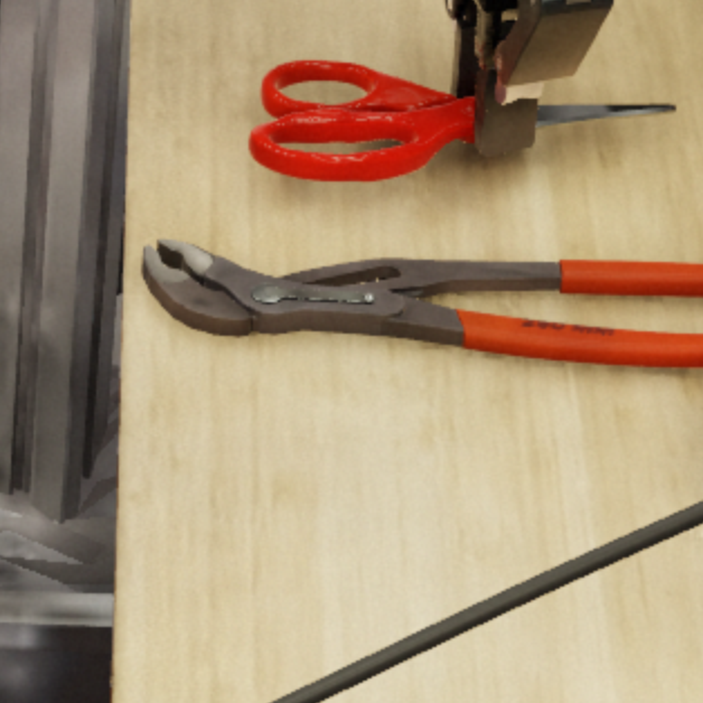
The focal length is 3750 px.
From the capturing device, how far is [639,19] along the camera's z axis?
1469 millimetres

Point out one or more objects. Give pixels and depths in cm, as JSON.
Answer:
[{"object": "red handled pliers", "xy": [381, 305], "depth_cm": 128.8}]

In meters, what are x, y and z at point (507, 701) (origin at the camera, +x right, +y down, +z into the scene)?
(0.048, 0.107, 1.150)

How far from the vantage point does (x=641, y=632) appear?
118.1 cm

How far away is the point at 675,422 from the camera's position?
1.267 meters

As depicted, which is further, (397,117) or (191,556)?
(397,117)

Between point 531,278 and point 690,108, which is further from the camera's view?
point 690,108

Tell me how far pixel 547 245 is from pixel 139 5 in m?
0.208

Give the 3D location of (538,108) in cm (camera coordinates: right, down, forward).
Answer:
(6.9, -8.9, 138.1)

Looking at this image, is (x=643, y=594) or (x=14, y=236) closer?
(x=643, y=594)

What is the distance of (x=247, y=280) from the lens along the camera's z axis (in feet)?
4.244

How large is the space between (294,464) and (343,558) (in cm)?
4.9

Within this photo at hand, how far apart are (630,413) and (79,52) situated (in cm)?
64.2

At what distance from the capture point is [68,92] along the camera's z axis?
1.862m

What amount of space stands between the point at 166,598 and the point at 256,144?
0.225m

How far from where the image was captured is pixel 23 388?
2002mm

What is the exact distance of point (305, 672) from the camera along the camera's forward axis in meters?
1.153

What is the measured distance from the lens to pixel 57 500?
202.0 cm
